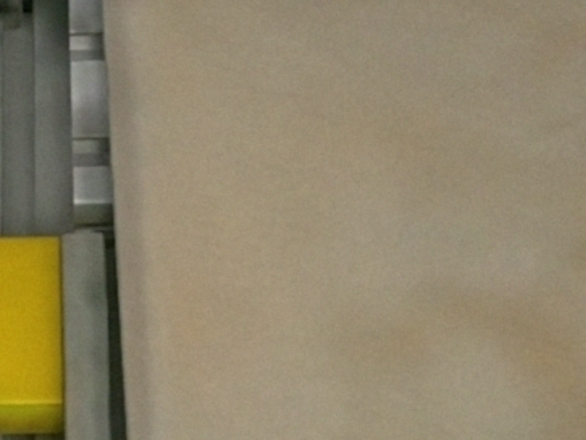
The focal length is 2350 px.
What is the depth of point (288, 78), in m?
0.583
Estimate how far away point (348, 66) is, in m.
0.584
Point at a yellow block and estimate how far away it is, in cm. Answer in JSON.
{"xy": [32, 390], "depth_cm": 57.4}
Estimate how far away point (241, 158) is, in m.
0.576
